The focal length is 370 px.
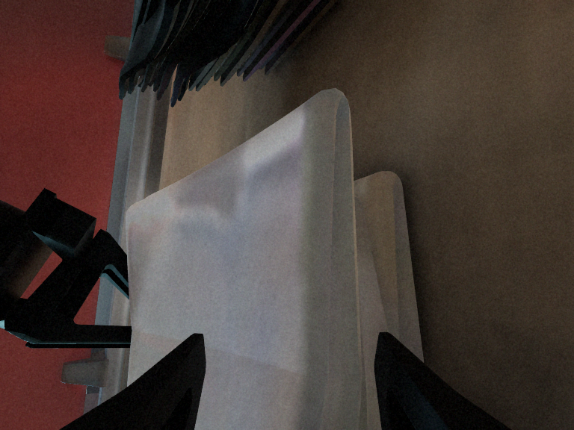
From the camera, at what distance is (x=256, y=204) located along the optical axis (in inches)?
4.80

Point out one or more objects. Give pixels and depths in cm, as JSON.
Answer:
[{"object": "folded black towel", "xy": [145, 29], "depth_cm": 18.2}, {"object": "folded white towel", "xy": [384, 198], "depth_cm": 13.1}]

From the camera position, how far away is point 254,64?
9.41 inches

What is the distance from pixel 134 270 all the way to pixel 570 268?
195 millimetres

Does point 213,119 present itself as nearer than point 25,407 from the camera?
Yes

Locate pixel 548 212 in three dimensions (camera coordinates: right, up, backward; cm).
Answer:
(6.6, 0.1, -9.2)

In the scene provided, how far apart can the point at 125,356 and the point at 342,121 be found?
0.715 m

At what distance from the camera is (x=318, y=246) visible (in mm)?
95

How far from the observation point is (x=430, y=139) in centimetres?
12.8

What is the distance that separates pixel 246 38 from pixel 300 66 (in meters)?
0.036

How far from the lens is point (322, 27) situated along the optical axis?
0.205 meters

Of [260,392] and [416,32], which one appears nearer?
[260,392]

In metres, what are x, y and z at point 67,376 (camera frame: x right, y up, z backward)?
(-0.394, -0.291, -0.658)

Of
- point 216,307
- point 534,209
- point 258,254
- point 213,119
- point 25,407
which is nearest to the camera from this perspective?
point 534,209

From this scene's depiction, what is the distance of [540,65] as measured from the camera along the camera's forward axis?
0.322ft

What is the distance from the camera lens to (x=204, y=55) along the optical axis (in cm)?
19.4

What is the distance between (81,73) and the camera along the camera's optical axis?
2.185ft
